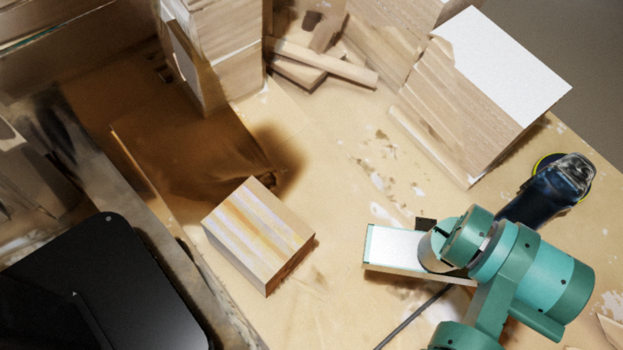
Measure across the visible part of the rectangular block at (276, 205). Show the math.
Physical span ≈ 12.9 cm
Edge pixels: (256, 178), (310, 249)
Span in pixels = √((310 - 256)² + (249 - 178)²) = 89 px
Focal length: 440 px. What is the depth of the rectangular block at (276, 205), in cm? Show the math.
Distance from the camera = focal length · physical span / span in pixels = 440 · 12.9 / 89 = 63.8 cm
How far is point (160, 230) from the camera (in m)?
1.474
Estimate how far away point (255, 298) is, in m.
0.645
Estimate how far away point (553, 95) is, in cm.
63.9
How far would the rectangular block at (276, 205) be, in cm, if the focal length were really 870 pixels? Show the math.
Distance from the camera = focal length · physical span / span in pixels = 870 · 12.9 / 89 = 126.1 cm
